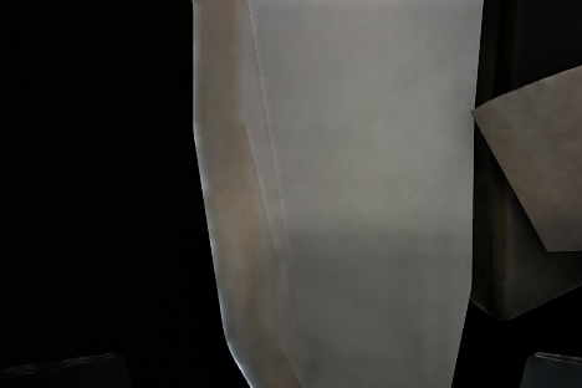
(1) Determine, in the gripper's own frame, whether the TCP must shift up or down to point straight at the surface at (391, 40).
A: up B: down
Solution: A: up
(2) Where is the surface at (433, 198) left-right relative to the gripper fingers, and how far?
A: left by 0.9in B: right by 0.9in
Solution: B: right by 0.9in
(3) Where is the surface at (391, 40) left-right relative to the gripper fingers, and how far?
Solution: right by 0.6in
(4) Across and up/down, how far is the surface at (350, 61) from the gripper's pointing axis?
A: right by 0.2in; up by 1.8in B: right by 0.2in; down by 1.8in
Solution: A: right by 0.2in; up by 1.8in
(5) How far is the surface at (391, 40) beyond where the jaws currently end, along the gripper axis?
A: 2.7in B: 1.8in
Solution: B: 1.8in
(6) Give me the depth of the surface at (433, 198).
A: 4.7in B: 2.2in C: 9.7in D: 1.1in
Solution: A: 4.7in
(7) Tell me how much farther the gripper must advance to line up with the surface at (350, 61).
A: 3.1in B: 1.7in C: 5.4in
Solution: B: 1.7in
